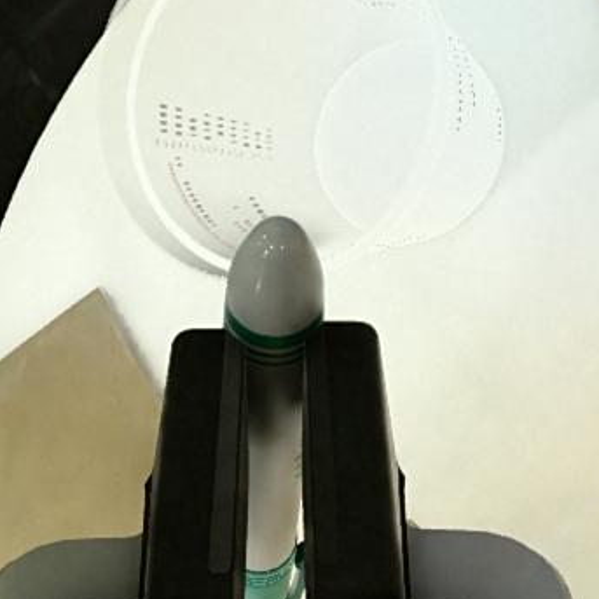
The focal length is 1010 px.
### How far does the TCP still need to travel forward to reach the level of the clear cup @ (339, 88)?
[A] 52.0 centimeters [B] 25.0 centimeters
[B]

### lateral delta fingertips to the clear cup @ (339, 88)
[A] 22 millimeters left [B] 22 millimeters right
[B]

